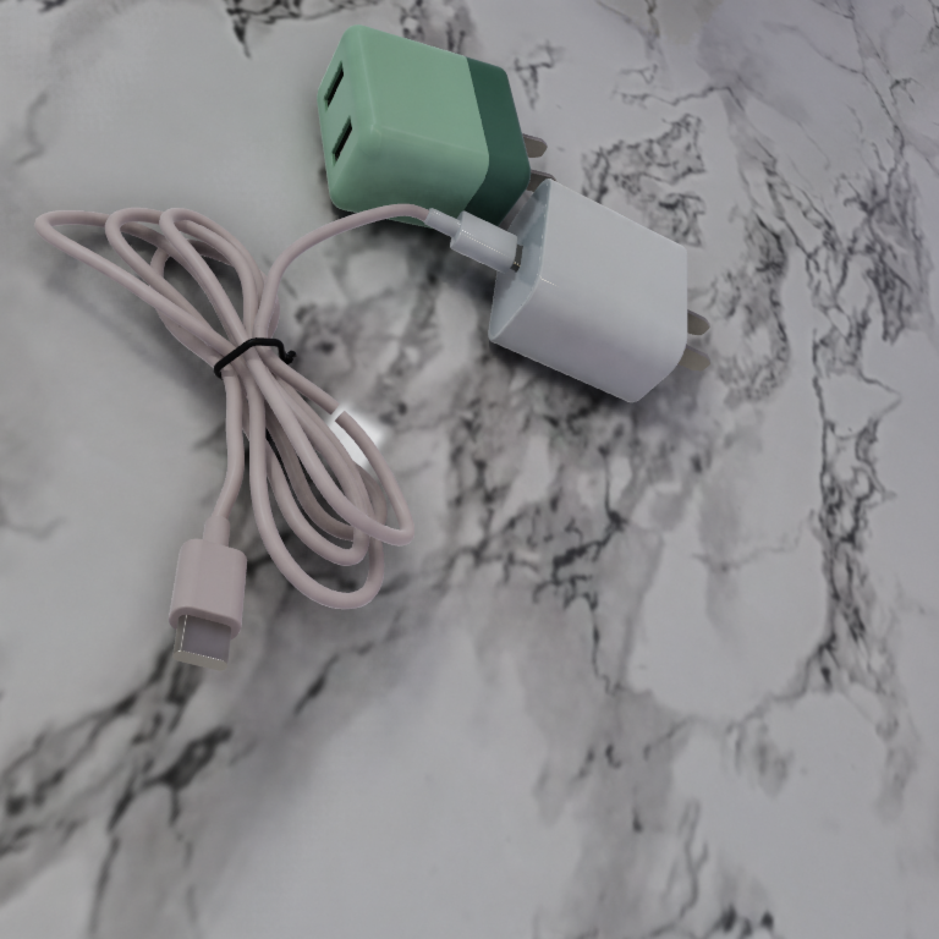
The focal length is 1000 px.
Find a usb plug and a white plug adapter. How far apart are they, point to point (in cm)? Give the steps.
Usb plug: at (465, 236), depth ≈ 24.0 cm
White plug adapter: at (580, 278), depth ≈ 23.6 cm
Gap across the image ≈ 2.9 cm
Depth gap = 24.0 - 23.6 = 0.4 cm
Straight-line distance = sqrt(gap across the image^2 + depth gap^2) = sqrt(2.9^2 + 0.4^2) = 2.9 cm
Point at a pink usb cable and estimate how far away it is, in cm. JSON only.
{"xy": [261, 331], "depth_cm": 19.4}
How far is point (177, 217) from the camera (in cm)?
20.9
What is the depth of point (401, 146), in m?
0.231
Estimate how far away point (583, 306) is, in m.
0.235
